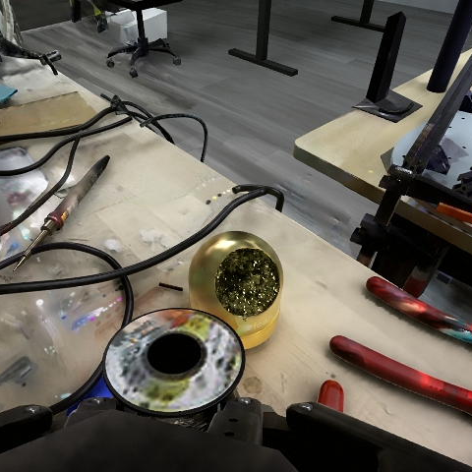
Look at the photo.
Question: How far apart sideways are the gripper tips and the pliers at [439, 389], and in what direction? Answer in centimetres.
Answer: right: 15.4 centimetres

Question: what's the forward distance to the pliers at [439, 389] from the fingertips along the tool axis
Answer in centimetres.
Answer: 6.9 centimetres

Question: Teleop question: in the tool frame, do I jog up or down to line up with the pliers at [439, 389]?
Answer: down

